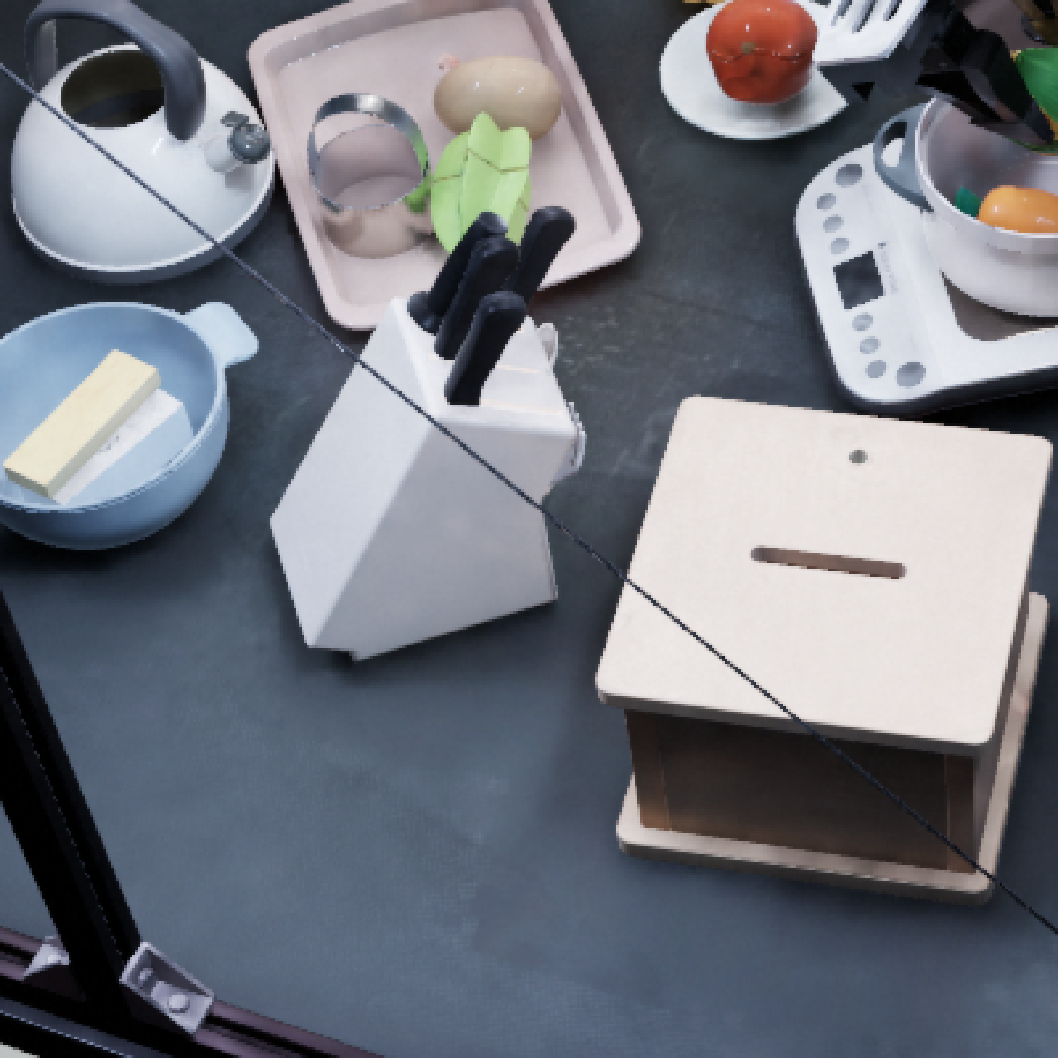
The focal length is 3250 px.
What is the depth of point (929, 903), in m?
1.259
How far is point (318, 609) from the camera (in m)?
1.328
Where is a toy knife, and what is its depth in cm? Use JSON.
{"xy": [509, 305], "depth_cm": 123.5}
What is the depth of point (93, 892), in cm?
117.5
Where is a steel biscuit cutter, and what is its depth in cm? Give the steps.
Pixel: (363, 149)
Opposite edges: (355, 93), (388, 256)
Size in pixels = √((388 − 355)² + (256 − 93)²) = 166 px
Actual size ≈ 8.0 cm
Distance from the camera = focal length × actual size / size in pixels = 3250 × 8.0 / 166 = 156.6 cm
